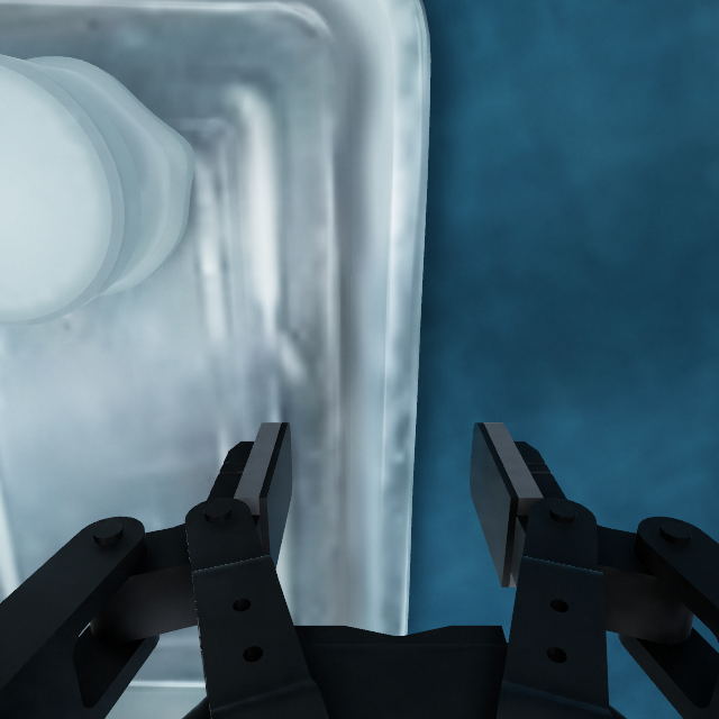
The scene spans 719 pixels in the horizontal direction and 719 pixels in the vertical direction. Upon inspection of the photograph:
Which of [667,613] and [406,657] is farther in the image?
[667,613]

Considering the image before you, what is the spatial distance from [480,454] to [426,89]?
0.282ft

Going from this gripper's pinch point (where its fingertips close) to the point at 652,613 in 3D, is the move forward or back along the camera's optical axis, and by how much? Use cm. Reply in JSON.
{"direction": "back", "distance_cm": 4.7}

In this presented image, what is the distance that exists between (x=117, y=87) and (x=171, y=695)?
19.9 centimetres

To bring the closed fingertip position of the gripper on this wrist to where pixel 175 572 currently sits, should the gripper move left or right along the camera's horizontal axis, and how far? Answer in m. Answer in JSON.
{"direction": "left", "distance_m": 0.038}

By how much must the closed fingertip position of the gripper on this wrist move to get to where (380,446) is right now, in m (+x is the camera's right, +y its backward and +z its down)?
(0.000, -0.012, -0.002)

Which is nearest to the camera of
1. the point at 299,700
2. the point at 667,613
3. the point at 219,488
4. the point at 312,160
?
the point at 299,700

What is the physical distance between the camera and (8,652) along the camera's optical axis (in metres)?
0.083

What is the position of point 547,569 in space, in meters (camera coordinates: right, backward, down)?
(0.029, -0.091, 0.032)

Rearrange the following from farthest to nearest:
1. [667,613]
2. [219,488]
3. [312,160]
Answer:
1. [312,160]
2. [219,488]
3. [667,613]

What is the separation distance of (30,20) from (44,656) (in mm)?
142

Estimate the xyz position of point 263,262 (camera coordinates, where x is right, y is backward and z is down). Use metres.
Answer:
(-0.026, -0.165, -0.027)

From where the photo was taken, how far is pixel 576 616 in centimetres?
8.2

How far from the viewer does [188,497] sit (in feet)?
0.625

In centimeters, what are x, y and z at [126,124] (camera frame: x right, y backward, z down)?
(-5.1, -13.2, -5.2)

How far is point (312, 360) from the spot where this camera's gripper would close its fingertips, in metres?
0.039

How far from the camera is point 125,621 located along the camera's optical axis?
10.7cm

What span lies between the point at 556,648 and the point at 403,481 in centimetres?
9.3

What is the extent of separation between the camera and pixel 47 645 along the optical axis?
3.35 inches

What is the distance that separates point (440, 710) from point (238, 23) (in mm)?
149

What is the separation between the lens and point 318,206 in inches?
6.31

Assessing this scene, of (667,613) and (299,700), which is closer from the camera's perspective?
(299,700)

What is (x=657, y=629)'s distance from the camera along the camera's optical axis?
10.8 centimetres

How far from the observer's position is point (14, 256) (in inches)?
4.71

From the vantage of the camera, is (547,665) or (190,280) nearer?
(547,665)

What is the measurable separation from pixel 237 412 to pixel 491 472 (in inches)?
3.17

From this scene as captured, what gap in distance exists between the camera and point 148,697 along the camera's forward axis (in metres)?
0.215
